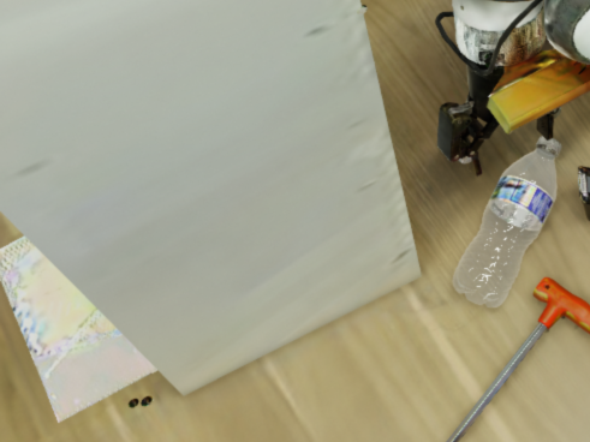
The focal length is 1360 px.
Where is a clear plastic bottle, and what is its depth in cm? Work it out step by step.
Location: (535, 178)
Edges: (472, 301), (549, 146)
Size in the image = √((549 − 472)² + (301 − 146)²) = 173 px
Real size ≈ 19.4 cm
Depth = focal length × real size / size in the image = 1360 × 19.4 / 173 = 152.5 cm
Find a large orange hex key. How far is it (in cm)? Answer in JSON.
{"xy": [566, 303], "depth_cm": 146.5}
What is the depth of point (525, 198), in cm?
147.1
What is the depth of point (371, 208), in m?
1.282
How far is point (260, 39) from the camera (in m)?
0.933
